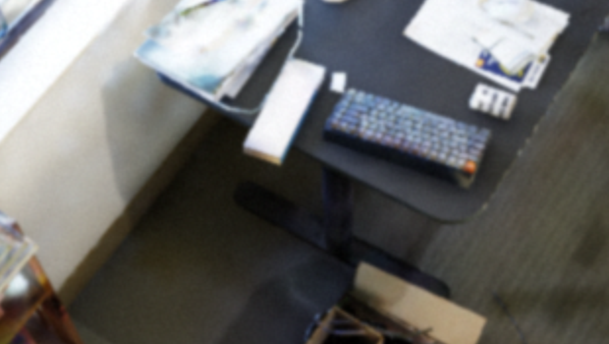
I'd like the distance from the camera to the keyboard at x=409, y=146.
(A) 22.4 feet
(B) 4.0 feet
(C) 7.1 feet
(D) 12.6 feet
C
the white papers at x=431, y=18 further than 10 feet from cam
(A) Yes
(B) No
B
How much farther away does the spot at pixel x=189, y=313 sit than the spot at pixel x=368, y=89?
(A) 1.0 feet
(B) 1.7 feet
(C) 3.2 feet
B
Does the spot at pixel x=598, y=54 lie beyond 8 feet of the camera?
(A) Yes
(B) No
A
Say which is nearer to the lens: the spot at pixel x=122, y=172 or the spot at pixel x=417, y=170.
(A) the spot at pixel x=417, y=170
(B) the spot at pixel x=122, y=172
A
